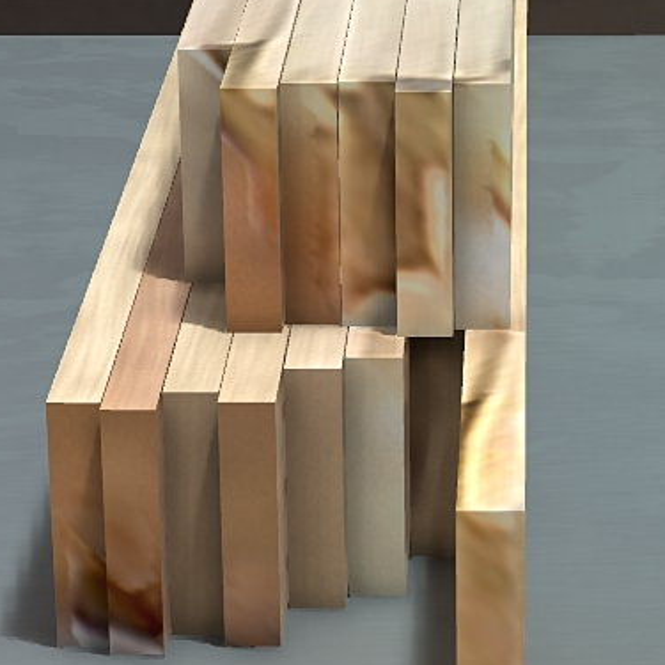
Straight-line distance, the surface at [391, 305] to the surface at [201, 70]? Give it in inches. Approximately 3.0 in.
How far away from the viewer does the surface at [201, 70] sit? Give it in inches. Estimated at 33.1 in.
Let me know whether the surface at [536, 359] is farther from the camera than 70 in. no
From the camera's point of view, is the surface at [582, 334] or the surface at [391, 305] farther away? The surface at [582, 334] is more distant.
I want to know how far the surface at [162, 587] is from the camera. Give it in inches. It's roughly 31.3 in from the lens.
Work out how far the surface at [405, 350] is from the camera's viewpoint. Give it in inches. It's about 32.4 in away.
Compute the depth of the surface at [307, 36] in camera coordinates. Give it in inches. I'd estimate 33.4 in.
how far apart the surface at [162, 587] and the surface at [536, 359]
Give it in inches. Somewhere around 8.6 in.
